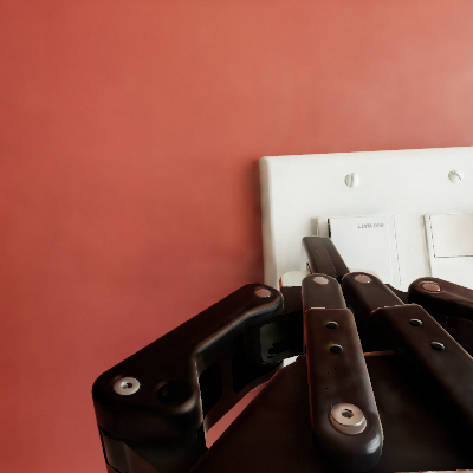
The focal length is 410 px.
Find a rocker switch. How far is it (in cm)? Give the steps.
Position in the image: (446, 243)
Endpoints: (464, 214), (468, 255)
Apparent size = √((468 - 464)² + (255 - 214)²) = 41 px
Real size ≈ 1.8 cm
Distance = focal length × real size / apparent size = 410 × 1.8 / 41 = 18.0 cm
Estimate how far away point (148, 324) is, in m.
0.180
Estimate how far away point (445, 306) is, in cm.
11.2
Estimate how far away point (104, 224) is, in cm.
18.9
